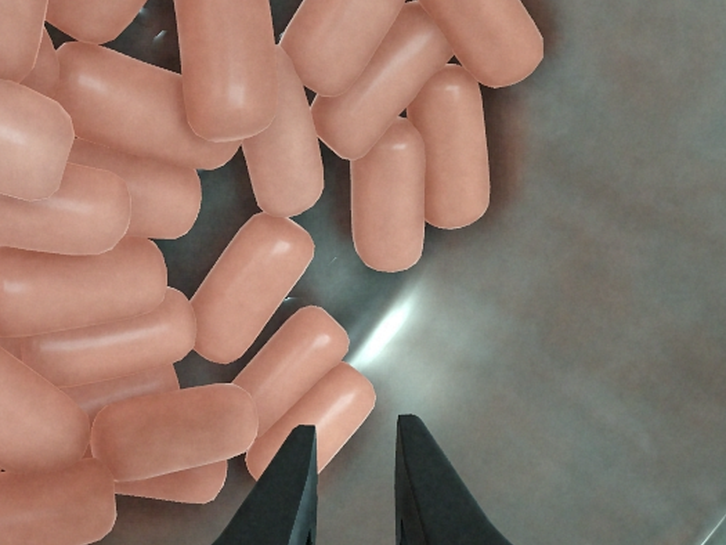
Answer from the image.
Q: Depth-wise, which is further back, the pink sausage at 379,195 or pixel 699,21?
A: the pink sausage at 379,195
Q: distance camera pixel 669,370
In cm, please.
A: 17.7 cm
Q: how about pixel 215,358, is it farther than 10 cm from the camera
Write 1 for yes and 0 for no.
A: 1
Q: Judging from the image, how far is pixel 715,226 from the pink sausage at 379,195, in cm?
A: 7.6 cm
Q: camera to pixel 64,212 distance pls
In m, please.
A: 0.132 m
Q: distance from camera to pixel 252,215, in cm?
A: 18.8 cm
